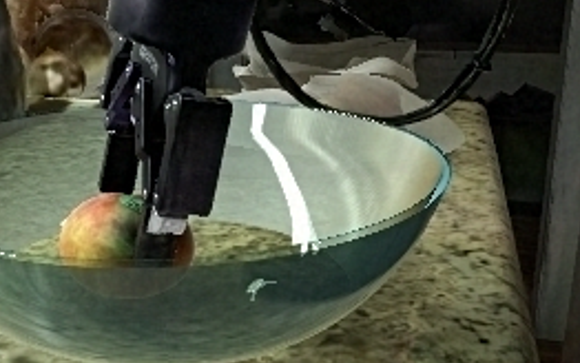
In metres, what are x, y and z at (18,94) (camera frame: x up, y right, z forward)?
(0.093, -0.290, 0.926)

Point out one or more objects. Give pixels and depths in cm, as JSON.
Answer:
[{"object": "glass bowl", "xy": [342, 180], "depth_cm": 55.5}]

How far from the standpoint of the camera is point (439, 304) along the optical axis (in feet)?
1.786

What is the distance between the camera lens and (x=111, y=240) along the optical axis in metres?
0.474

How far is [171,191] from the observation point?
0.420 metres

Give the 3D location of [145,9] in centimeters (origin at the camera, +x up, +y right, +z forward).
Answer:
(8.4, -7.1, 42.8)

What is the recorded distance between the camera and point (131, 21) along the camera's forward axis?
0.434 metres

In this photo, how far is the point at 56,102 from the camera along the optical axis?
987 millimetres

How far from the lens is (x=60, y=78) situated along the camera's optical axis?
99.0 centimetres

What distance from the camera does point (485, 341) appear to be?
0.499 m

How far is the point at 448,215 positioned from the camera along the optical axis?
0.704m
